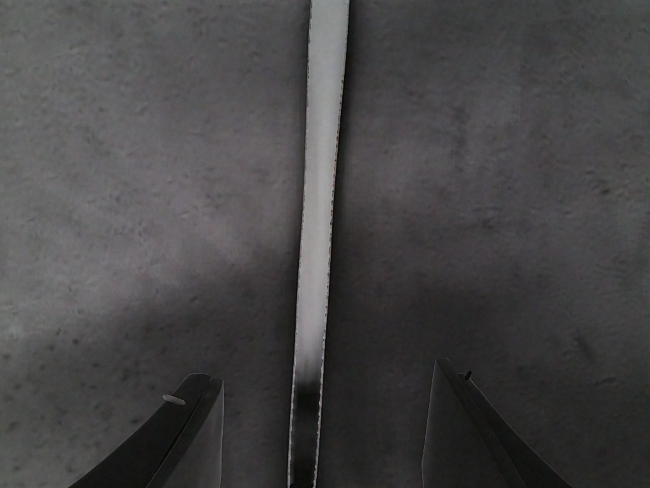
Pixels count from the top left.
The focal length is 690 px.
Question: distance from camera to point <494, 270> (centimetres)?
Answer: 16.0

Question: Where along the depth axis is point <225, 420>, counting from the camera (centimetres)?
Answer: 15.4

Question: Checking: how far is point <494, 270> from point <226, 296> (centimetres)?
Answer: 6.2

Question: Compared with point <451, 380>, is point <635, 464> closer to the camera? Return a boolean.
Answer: false

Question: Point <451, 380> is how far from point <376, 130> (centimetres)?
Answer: 7.3

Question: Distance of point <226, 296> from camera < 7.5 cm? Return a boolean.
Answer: false

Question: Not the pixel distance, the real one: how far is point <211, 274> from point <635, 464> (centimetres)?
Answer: 10.5

